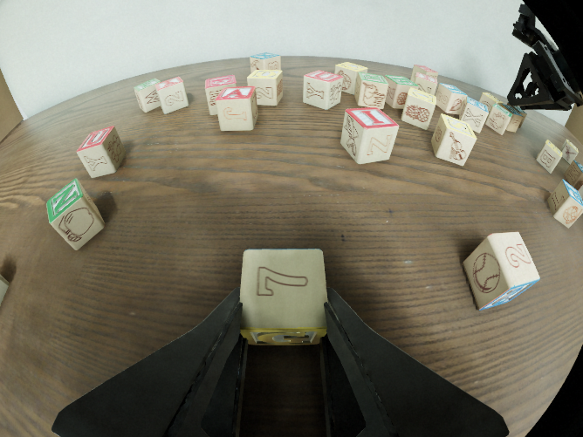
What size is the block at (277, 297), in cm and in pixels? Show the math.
Real size ~ 2.9 cm
Opposite edges: (240, 297), (327, 297)
Size in pixels = 327 - 240 = 87 px
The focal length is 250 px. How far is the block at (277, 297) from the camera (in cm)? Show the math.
Distance = focal length * real size / size in pixels = 250 * 2.9 / 87 = 8.3 cm
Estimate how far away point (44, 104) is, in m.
0.365
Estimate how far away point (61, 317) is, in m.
0.098
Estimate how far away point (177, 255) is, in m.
0.126
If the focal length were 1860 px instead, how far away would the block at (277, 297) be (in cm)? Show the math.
Distance = focal length * real size / size in pixels = 1860 * 2.9 / 87 = 62.0 cm
